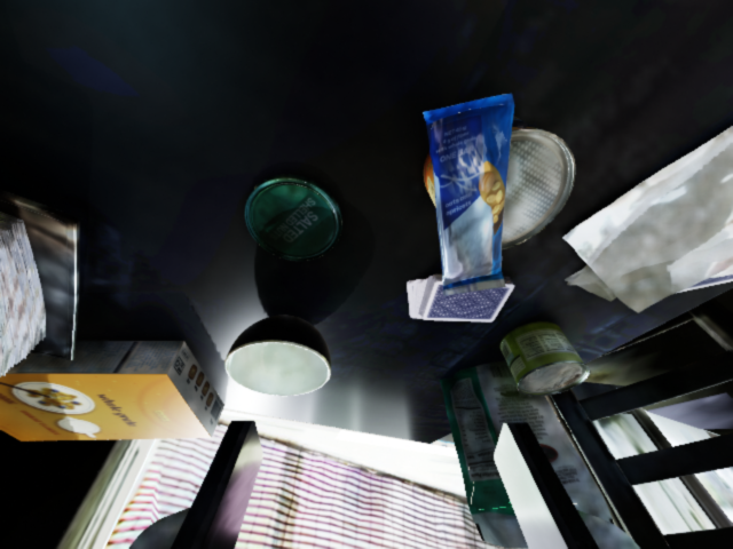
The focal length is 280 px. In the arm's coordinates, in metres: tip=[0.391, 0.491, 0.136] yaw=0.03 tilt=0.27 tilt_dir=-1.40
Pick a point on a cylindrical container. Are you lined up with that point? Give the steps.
Cylindrical container: pixel (550, 142)
Where the gripper would land: (363, 198)
Error right in the picture ~ 0.109 m
Error up in the picture ~ 0.063 m
Picture right, in the arm's axes = (cos(yaw), sin(yaw)) = (cos(0.03), sin(0.03)) = (1.000, 0.030)
Picture up, in the arm's axes = (-sin(yaw), cos(yaw)) = (-0.030, 1.000)
Move = error right * picture right + error up * picture up = 0.109 * (1.000, 0.030) + 0.063 * (-0.030, 1.000) = (0.107, 0.066) m
Target = tip + move = (0.391, 0.491) + (0.107, 0.066) = (0.498, 0.557) m
Distance to move = sqrt(0.107**2 + 0.066**2) = 0.126 m
Lined up (within 0.02 m)? 0.126 >= 0.02, so no
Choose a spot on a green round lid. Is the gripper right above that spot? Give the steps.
Green round lid: pixel (300, 224)
Where the gripper would land: (363, 198)
Error right in the picture ~ -0.058 m
Error up in the picture ~ -0.022 m
Picture right, in the arm's axes = (cos(yaw), sin(yaw)) = (cos(0.03), sin(0.03)) = (1.000, 0.030)
Picture up, in the arm's axes = (-sin(yaw), cos(yaw)) = (-0.030, 1.000)
Move = error right * picture right + error up * picture up = -0.058 * (1.000, 0.030) + (-0.022) * (-0.030, 1.000) = (-0.057, -0.024) m
Target = tip + move = (0.391, 0.491) + (-0.057, -0.024) = (0.334, 0.467) m
Distance to move = sqrt((-0.057)**2 + (-0.024)**2) = 0.062 m
Lined up (within 0.02 m)? 0.062 >= 0.02, so no
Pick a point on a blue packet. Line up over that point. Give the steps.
Blue packet: pixel (473, 136)
Where the gripper would land: (363, 198)
Error right in the picture ~ 0.059 m
Error up in the picture ~ 0.069 m
Picture right, in the arm's axes = (cos(yaw), sin(yaw)) = (cos(0.03), sin(0.03)) = (1.000, 0.030)
Picture up, in the arm's axes = (-sin(yaw), cos(yaw)) = (-0.030, 1.000)
Move = error right * picture right + error up * picture up = 0.059 * (1.000, 0.030) + 0.069 * (-0.030, 1.000) = (0.057, 0.071) m
Target = tip + move = (0.391, 0.491) + (0.057, 0.071) = (0.448, 0.562) m
Distance to move = sqrt(0.057**2 + 0.071**2) = 0.091 m
Lined up before moving (within 0.02 m)? 0.091 >= 0.02, so no
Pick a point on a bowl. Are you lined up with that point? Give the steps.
Bowl: pixel (274, 365)
Where the gripper would land: (363, 198)
Error right in the picture ~ -0.117 m
Error up in the picture ~ -0.214 m
Picture right, in the arm's axes = (cos(yaw), sin(yaw)) = (cos(0.03), sin(0.03)) = (1.000, 0.030)
Picture up, in the arm's axes = (-sin(yaw), cos(yaw)) = (-0.030, 1.000)
Move = error right * picture right + error up * picture up = -0.117 * (1.000, 0.030) + (-0.214) * (-0.030, 1.000) = (-0.111, -0.218) m
Target = tip + move = (0.391, 0.491) + (-0.111, -0.218) = (0.280, 0.273) m
Distance to move = sqrt((-0.111)**2 + (-0.218)**2) = 0.245 m
Lined up (within 0.02 m)? 0.245 >= 0.02, so no
